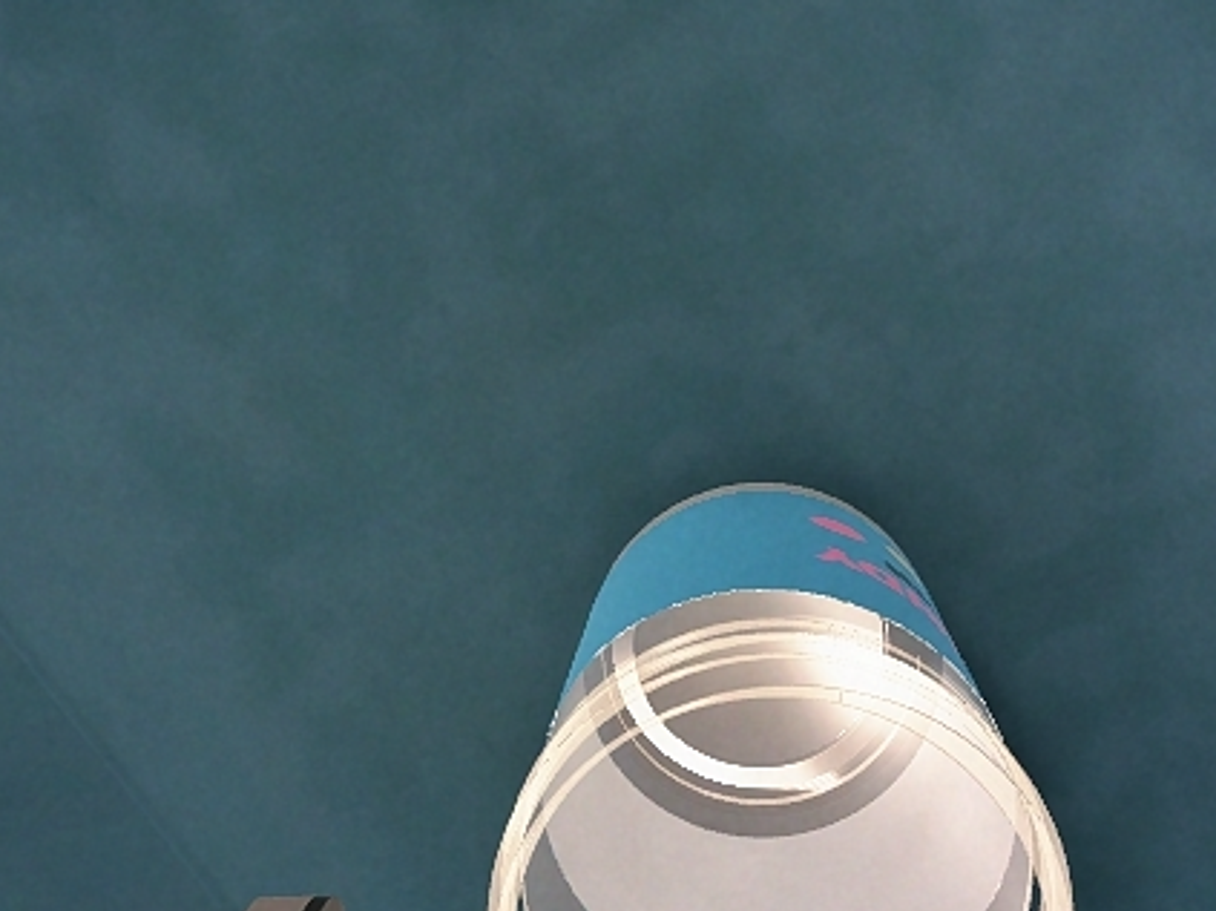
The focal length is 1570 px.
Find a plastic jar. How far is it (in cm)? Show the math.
Location: (892, 834)
Edges: (537, 758), (1014, 758)
Size in the image = 1014 - 537 = 477 px
Physical size ≈ 4.5 cm
Depth = focal length · physical size / size in the image = 1570 · 4.5 / 477 = 14.8 cm
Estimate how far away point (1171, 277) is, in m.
0.238
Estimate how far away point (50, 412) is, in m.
0.242
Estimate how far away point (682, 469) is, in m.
0.244
